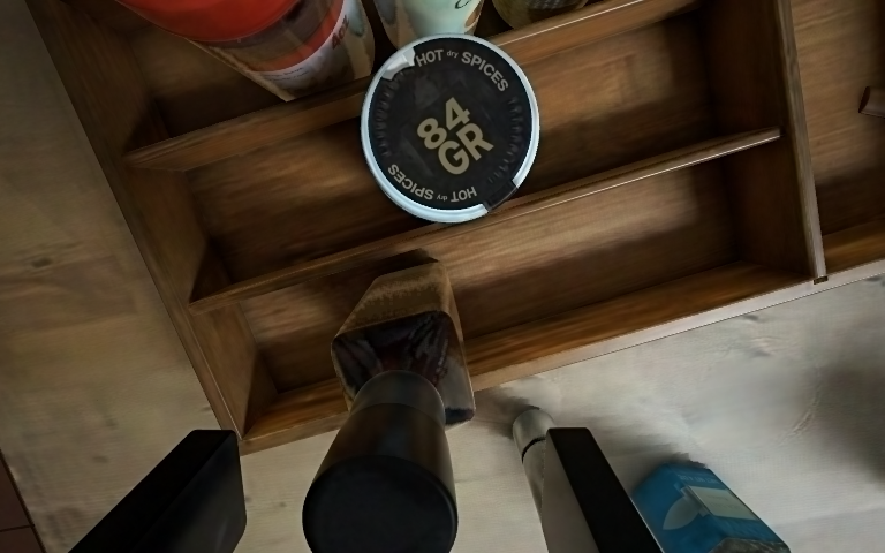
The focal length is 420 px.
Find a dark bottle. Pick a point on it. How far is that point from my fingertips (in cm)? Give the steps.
Where the fingertips would meet: pixel (395, 462), depth ≈ 8.1 cm
Dark bottle: pixel (418, 360), depth ≈ 11.3 cm
Ahead = object depth - fingertip depth = 11.3 - 8.1 = 3.2 cm
Right of the fingertips ≈ 0.3 cm
Down from the fingertips ≈ -1.3 cm
Total distance = sqrt(ahead^2 + right^2 + down^2) = sqrt(3.2^2 + 0.3^2 + (-1.3)^2) = 3.5 cm
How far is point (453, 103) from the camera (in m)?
0.119
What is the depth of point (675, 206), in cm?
21.1
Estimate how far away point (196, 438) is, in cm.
7.0
